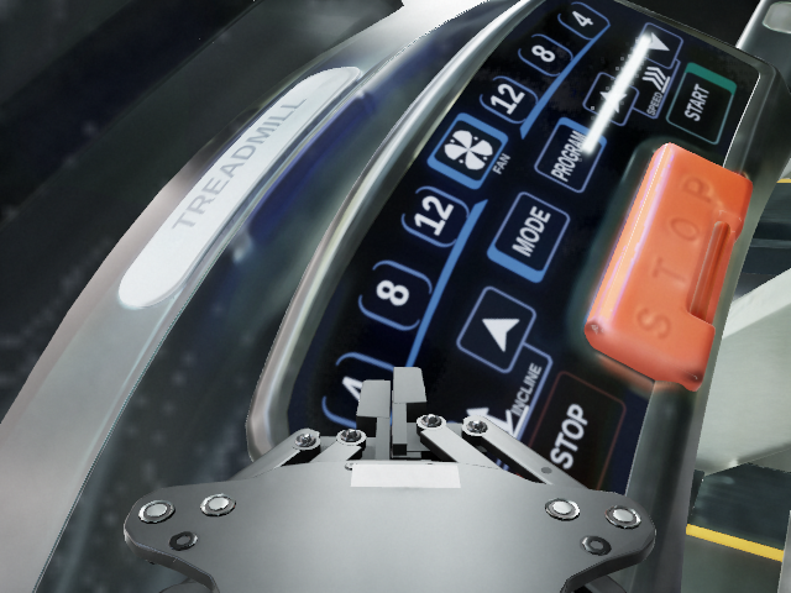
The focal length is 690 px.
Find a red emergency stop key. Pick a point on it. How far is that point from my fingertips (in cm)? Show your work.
Where the fingertips would meet: at (391, 389), depth ≈ 18.9 cm
Red emergency stop key: at (675, 243), depth ≈ 27.6 cm
Ahead = object depth − fingertip depth = 27.6 − 18.9 = 8.7 cm
Right of the fingertips ≈ 11.2 cm
Down from the fingertips ≈ -4.6 cm
Total distance = √(ahead² + right² + down²) = √(8.7² + 11.2² + (-4.6)²) = 14.9 cm
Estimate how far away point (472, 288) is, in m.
0.257
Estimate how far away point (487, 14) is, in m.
0.470
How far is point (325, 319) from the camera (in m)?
0.239
